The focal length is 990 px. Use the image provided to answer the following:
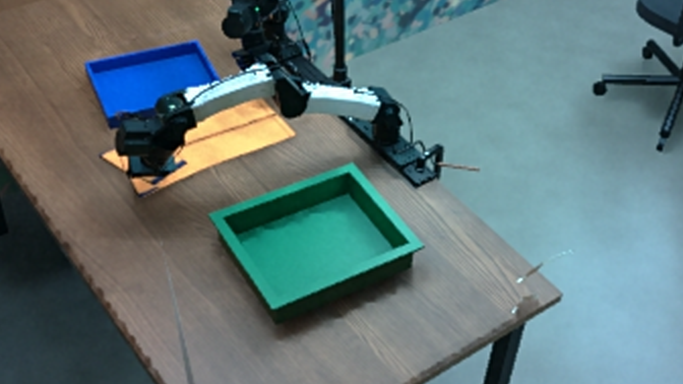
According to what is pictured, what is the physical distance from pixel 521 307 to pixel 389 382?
1.136 ft

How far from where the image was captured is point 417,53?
3.970 metres

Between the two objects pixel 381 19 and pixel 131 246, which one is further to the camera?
pixel 381 19

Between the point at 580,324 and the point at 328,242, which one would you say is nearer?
the point at 328,242

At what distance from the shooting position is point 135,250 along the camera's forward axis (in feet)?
7.001

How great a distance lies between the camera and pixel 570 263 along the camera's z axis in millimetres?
3174

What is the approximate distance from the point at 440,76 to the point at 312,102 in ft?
5.864

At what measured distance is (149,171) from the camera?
84.55 inches

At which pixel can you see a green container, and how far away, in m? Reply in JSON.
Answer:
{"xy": [297, 250], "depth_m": 2.148}

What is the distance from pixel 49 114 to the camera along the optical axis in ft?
8.016

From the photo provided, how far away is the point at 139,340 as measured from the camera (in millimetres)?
1965

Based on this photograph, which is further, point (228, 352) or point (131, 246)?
point (131, 246)

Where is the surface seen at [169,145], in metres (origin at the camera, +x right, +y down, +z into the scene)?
(-0.355, -0.097, 2.071)

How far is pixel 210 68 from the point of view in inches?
100.25

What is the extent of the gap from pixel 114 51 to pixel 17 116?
13.25 inches

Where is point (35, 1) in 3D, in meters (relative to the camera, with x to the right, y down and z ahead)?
(-0.847, -0.531, 2.786)

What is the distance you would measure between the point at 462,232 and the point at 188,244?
606mm

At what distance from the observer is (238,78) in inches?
81.68
